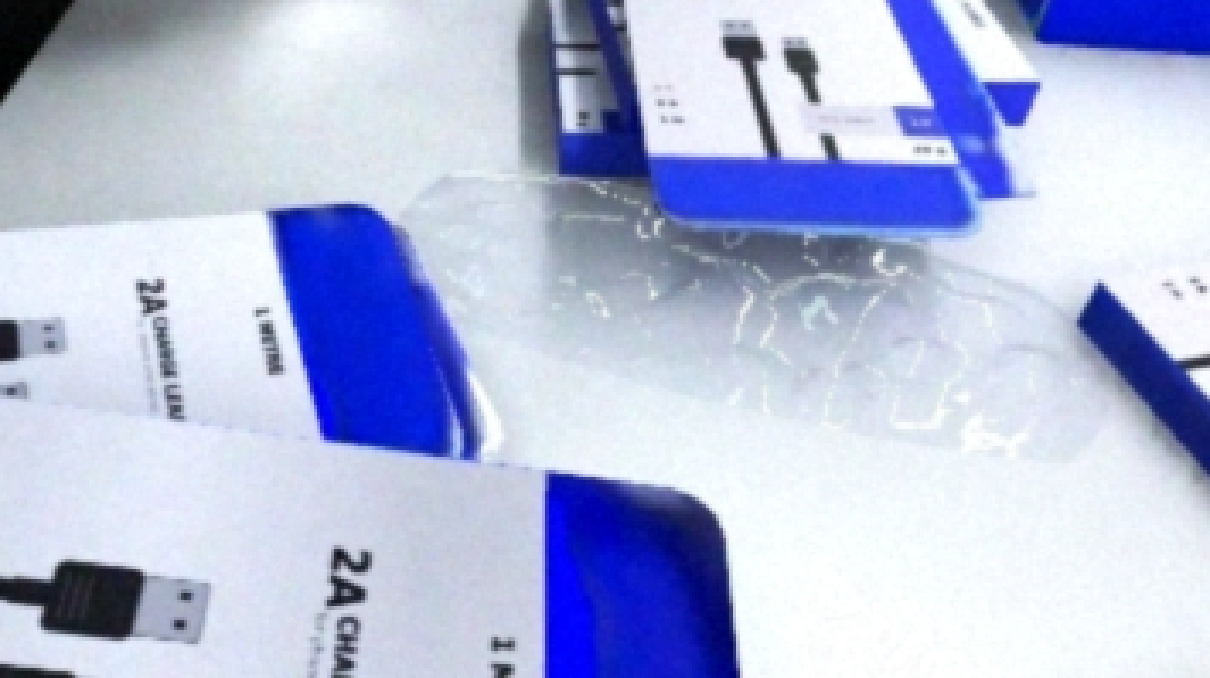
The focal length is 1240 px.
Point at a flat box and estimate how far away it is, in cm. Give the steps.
Location: (874, 90)
Edges: (634, 71), (974, 71)
Size in pixels = 974 - 634 = 340 px
Real size ~ 12.3 cm
Depth = focal length * real size / size in pixels = 1240 * 12.3 / 340 = 44.9 cm
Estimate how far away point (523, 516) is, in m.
0.246
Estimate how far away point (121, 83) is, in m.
0.506
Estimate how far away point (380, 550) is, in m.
0.236
